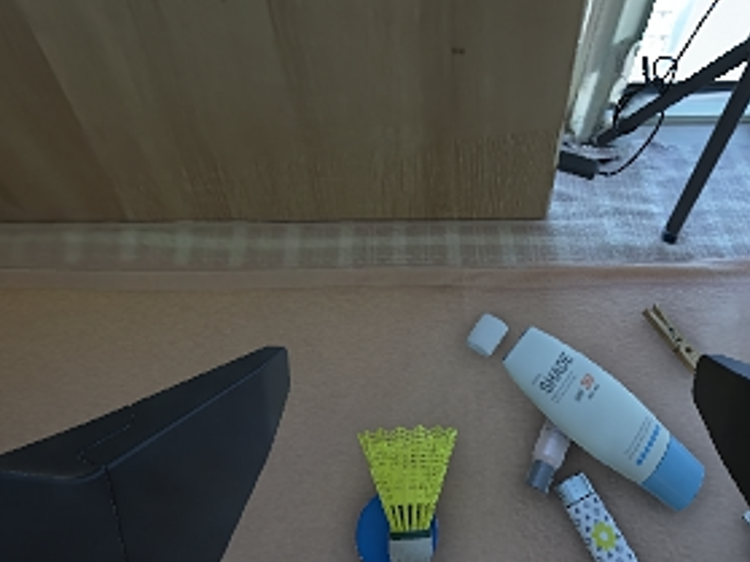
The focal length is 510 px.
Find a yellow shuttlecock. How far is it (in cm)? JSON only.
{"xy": [401, 552], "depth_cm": 30.2}
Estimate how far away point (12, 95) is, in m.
0.401
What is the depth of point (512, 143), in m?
0.429
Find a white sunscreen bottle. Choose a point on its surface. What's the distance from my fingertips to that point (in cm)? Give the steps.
Where the fingertips would meet: at (490, 375), depth: about 10.9 cm
White sunscreen bottle: at (568, 383), depth: about 35.3 cm
Ahead = object depth - fingertip depth = 35.3 - 10.9 = 24.4 cm
Right of the fingertips: about 8.0 cm
Down from the fingertips: about 5.7 cm
Total distance = sqrt(ahead^2 + right^2 + down^2) = sqrt(24.4^2 + 8.0^2 + 5.7^2) = 26.3 cm
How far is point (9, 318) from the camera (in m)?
0.435
